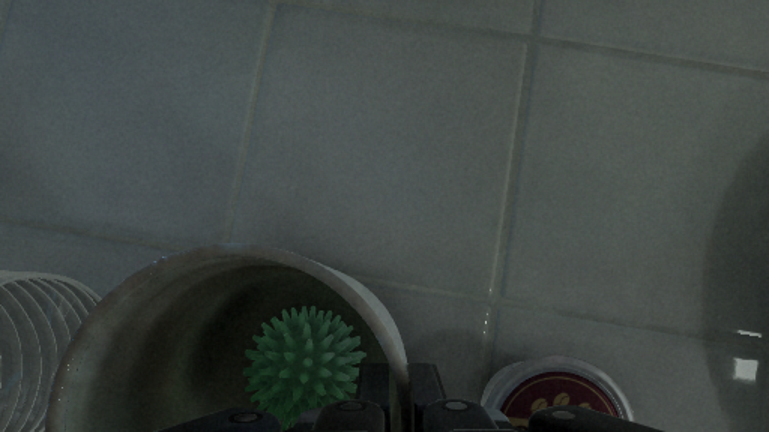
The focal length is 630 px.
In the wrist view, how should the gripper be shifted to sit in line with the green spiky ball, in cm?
left 2.5 cm / up 0.2 cm
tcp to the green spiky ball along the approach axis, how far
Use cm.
4.3 cm
